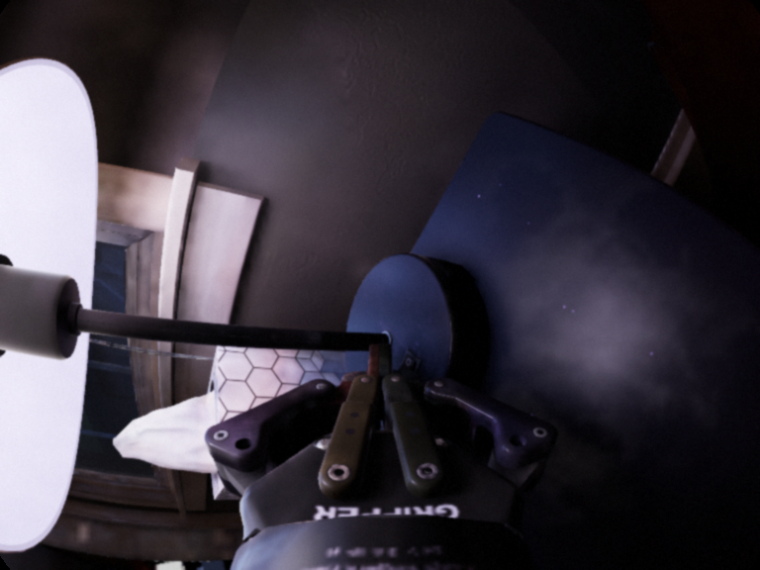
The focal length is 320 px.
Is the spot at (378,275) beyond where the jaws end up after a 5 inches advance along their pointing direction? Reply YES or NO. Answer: NO
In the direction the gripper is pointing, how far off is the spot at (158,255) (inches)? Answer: 5.3 inches
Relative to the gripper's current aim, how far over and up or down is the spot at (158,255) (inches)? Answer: left 9.7 inches, up 1.7 inches
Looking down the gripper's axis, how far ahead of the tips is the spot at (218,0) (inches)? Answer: 1.8 inches
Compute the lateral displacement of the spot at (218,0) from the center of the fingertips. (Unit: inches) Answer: left 5.0 inches
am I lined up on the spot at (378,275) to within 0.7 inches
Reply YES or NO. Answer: NO
